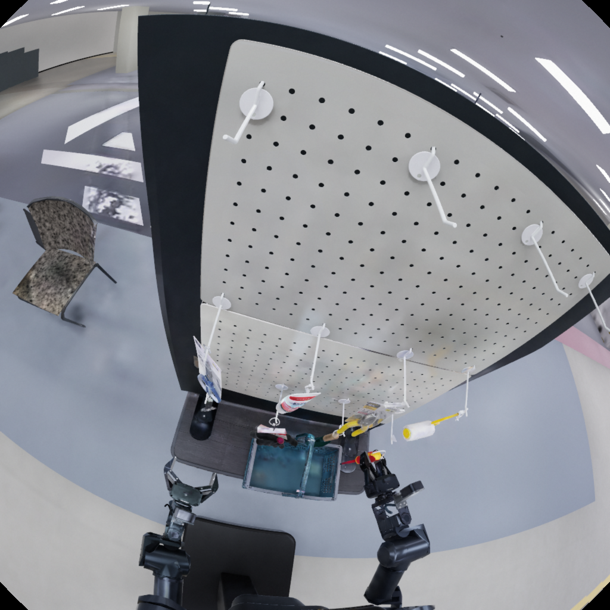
**Give me the range from the camera to the spot at x=389, y=247. I need it in cm. Round it. Reply in plain English.**
It's 33 centimetres away.

**Say the depth of the yellow handled pliers near x=374, y=413. I need it in cm. Round it. Reply in plain English.**
About 53 centimetres.

**Judging from the image, how far is the black gloves near x=263, y=435 from the yellow handled pliers near x=374, y=413, in cm? Round it. Reply in plain English.**
Straight line: 35 centimetres.

**Could you work out the distance between the blue handled scissors near x=214, y=376 and the blue basket near x=274, y=466, in cm? Round it. Reply in plain English.**
Around 63 centimetres.

**distance camera the blue basket near x=274, y=466
I need it in cm. Round it. Reply in plain English.**
The depth is 92 centimetres.

**depth check: the paint roller near x=429, y=426 vs the blue handled scissors near x=214, y=376, which is farther
Reply in plain English.**
The paint roller is further.

**Of the black gloves near x=263, y=435 and the spot at x=509, y=358, which has the smaller depth? Reply in plain English.**
The spot at x=509, y=358 sits closer.

